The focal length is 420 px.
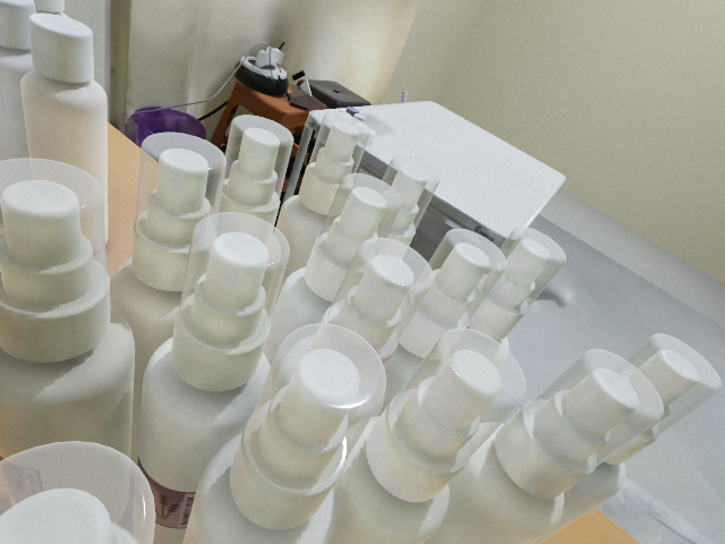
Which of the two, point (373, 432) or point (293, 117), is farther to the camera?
point (293, 117)

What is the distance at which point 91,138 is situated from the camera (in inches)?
8.96

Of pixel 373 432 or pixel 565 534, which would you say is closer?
pixel 373 432

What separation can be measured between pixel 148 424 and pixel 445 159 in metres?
1.354

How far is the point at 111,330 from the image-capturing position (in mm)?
118

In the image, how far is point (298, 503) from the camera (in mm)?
85

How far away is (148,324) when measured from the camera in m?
0.130

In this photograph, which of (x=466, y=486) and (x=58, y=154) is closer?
(x=466, y=486)

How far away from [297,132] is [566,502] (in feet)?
5.108

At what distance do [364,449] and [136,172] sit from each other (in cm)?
33.9

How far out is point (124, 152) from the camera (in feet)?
1.237

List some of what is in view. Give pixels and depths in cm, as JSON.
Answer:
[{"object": "cable reel", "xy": [263, 77], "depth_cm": 150.5}]

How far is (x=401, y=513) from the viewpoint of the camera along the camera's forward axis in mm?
109

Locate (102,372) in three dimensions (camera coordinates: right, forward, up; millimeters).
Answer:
(-68, 110, -26)

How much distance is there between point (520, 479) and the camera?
12.2 centimetres

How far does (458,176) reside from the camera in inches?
50.47

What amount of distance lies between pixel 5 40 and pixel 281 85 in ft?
4.765

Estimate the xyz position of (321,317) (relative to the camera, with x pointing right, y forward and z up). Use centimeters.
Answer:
(-1.5, 15.5, -1.7)
